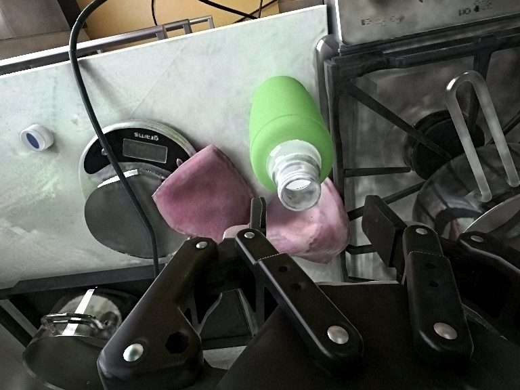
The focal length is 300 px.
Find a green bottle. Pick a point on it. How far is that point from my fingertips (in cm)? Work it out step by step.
Where the fingertips would meet: pixel (312, 209), depth ≈ 17.0 cm
Green bottle: pixel (291, 119), depth ≈ 21.2 cm
Ahead = object depth − fingertip depth = 21.2 − 17.0 = 4.2 cm
Right of the fingertips ≈ -0.8 cm
Down from the fingertips ≈ -6.2 cm
Straight-line distance = √(ahead² + right² + down²) = √(4.2² + (-0.8)² + (-6.2)²) = 7.5 cm
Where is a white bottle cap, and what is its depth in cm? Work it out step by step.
Location: (41, 135)
Edge pixels: (25, 145), (48, 130)
Size in the image = √((48 − 25)² + (145 − 130)²) = 27 px
True size ≈ 3.4 cm
Depth = focal length × true size ÷ size in the image = 300 × 3.4 ÷ 27 = 37.8 cm
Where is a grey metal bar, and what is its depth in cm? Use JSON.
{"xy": [151, 34], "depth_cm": 38.3}
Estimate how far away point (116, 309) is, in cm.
47.0
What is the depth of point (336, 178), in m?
0.370
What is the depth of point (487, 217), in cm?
38.6
